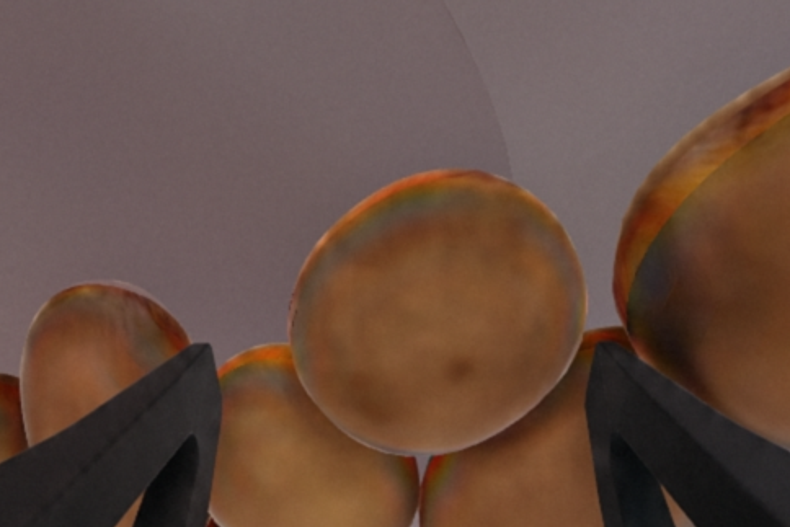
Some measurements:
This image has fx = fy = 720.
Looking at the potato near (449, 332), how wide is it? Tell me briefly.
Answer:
5.3 centimetres, roughly.
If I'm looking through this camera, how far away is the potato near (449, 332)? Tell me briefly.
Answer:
About 11.5 centimetres.
